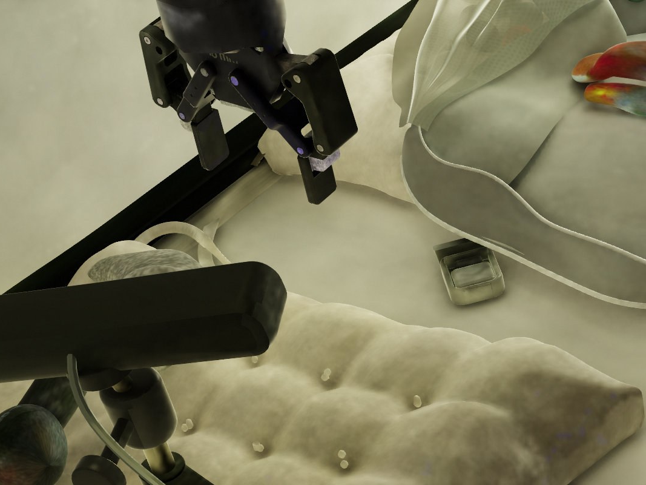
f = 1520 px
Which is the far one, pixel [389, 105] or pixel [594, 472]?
Pixel [389, 105].
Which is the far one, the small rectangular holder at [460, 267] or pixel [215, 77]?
The small rectangular holder at [460, 267].
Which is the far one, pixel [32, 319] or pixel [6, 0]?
Pixel [6, 0].
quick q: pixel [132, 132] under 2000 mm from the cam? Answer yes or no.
Yes.
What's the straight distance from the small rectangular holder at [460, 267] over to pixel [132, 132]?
269 mm.
